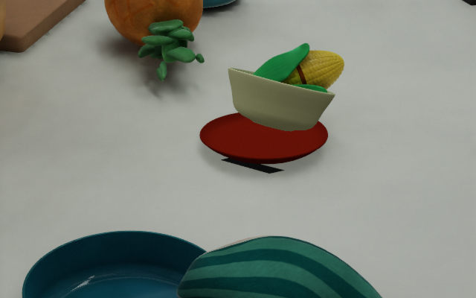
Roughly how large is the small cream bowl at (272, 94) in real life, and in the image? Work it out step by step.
Actual size ≈ 6.8 cm
Edges: (232, 91), (321, 114)
Size in pixels = √((321 − 232)² + (114 − 91)²) = 92 px
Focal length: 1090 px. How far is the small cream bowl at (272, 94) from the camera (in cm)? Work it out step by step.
Depth = focal length × actual size ÷ size in pixels = 1090 × 6.8 ÷ 92 = 80.6 cm
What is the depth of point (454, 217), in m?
0.726
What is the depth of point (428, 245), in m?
0.695
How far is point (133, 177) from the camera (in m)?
0.769
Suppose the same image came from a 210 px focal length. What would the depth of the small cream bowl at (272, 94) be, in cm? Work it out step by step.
Depth = focal length × actual size ÷ size in pixels = 210 × 6.8 ÷ 92 = 15.5 cm
